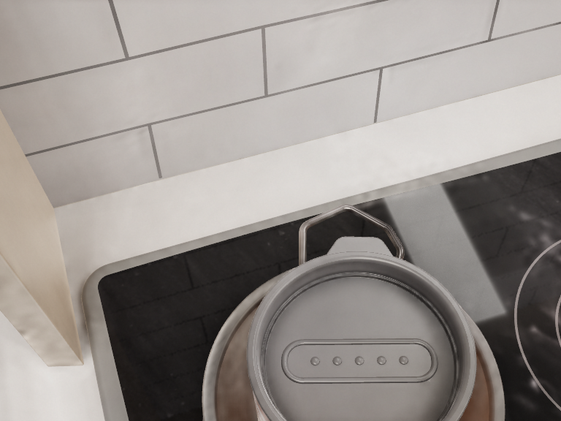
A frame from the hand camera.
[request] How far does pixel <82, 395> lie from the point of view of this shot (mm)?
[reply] The z-distance from the camera to pixel <82, 395> is 288 millimetres.
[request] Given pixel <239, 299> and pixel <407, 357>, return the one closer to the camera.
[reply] Weighing pixel <239, 299> against pixel <407, 357> for camera distance, the nearer is pixel <407, 357>.
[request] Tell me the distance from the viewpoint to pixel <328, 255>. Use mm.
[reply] The depth at pixel <328, 255> is 238 millimetres.
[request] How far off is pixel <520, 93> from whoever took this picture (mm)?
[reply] From the look of it, pixel <520, 93> is 359 millimetres from the camera.
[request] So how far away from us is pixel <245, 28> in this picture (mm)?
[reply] From the lens, pixel <245, 28> is about 282 millimetres away.
